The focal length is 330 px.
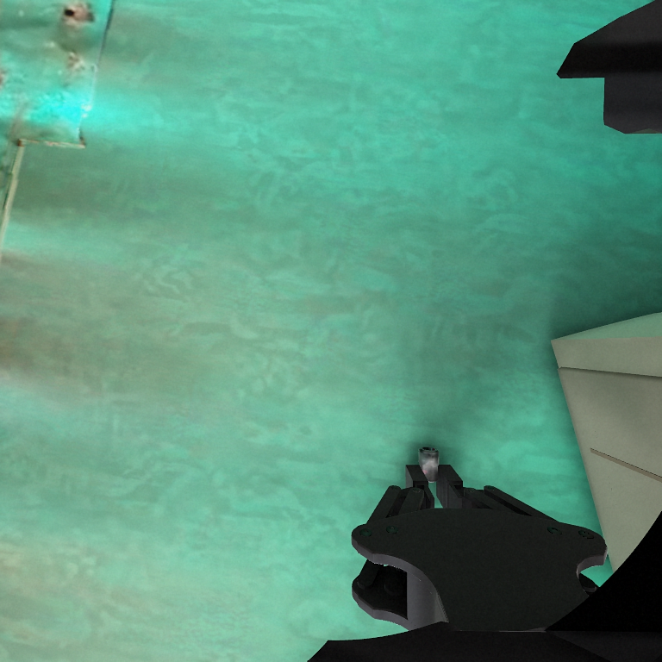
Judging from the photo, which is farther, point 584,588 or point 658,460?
point 658,460

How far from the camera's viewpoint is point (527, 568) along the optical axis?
0.104 meters

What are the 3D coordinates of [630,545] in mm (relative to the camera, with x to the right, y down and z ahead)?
(152, 109, 168)

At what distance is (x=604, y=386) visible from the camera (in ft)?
0.531

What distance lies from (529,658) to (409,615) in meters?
0.126

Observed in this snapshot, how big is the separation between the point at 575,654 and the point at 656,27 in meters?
0.023

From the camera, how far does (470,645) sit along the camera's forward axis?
0.013 meters

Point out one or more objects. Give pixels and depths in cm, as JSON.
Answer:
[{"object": "grey socket", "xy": [429, 458], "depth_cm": 18.1}]

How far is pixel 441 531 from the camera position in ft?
0.405

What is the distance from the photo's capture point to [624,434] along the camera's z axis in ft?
0.513

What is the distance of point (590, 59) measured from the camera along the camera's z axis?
0.012m

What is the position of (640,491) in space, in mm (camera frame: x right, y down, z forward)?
(145, 75, 155)

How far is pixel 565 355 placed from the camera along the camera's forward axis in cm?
18.6

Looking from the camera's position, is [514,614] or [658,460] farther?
[658,460]

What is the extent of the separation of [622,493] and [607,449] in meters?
0.021

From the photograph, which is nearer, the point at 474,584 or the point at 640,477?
the point at 474,584

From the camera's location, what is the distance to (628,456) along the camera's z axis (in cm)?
15.7

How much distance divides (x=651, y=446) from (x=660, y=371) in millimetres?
36
